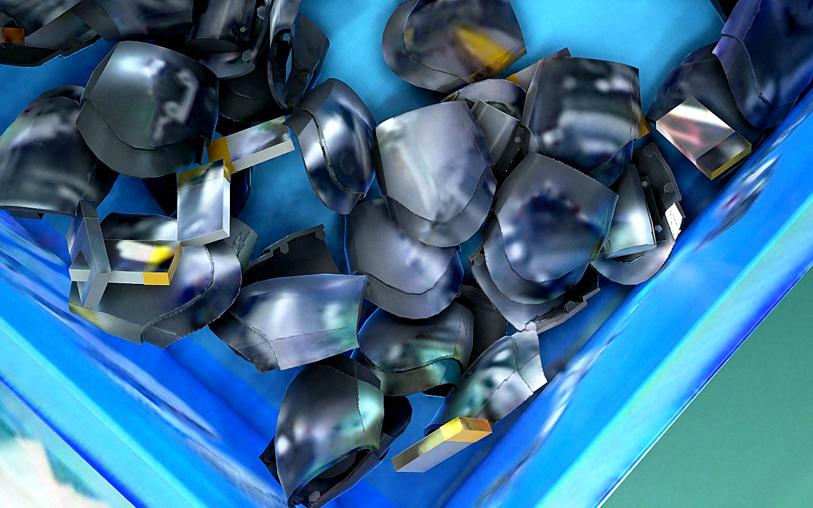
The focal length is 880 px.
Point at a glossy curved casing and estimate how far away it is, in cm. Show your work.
Position in the image: (321, 434)
Endpoints: (275, 452), (379, 379)
Apparent size = √((379 − 275)² + (452 − 379)²) = 127 px
Physical size ≈ 5.0 cm
Distance = focal length × physical size / apparent size = 880 × 5.0 / 127 = 34.6 cm
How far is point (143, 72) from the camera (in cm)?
34.3
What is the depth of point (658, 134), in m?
0.41
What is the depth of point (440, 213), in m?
0.37
